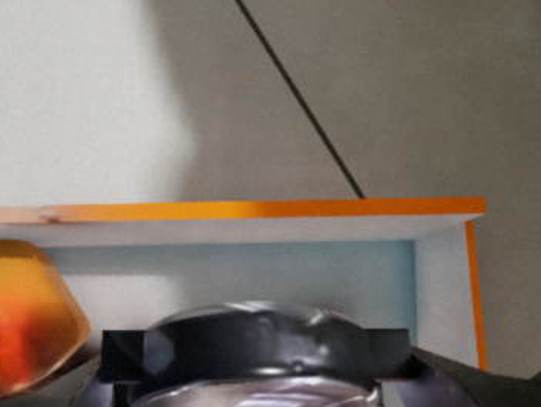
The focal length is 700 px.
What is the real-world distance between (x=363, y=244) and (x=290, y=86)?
7.1 centimetres

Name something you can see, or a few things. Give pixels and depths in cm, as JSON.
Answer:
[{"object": "dark wristwatch", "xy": [308, 360], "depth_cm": 10.9}, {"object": "orange yellow block", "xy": [17, 323], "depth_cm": 21.8}]

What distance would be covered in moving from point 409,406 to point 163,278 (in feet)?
0.54

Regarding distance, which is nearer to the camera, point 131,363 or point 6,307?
point 131,363

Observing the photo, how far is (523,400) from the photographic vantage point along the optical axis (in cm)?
9.3

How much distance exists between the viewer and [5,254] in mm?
219

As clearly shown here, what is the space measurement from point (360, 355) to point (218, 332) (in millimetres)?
25

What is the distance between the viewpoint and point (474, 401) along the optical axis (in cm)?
9.3

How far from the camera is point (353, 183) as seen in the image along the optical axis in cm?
28.7

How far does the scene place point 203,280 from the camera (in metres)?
0.27

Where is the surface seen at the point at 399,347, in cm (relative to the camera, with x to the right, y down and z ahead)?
(2.2, 2.5, 12.1)

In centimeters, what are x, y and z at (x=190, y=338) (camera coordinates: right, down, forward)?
(-1.3, 2.2, 11.0)

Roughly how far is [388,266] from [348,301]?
2.1cm

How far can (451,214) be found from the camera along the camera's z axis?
17.5 cm

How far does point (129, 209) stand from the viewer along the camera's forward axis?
16.9 cm

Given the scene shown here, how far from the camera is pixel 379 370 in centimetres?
11.9
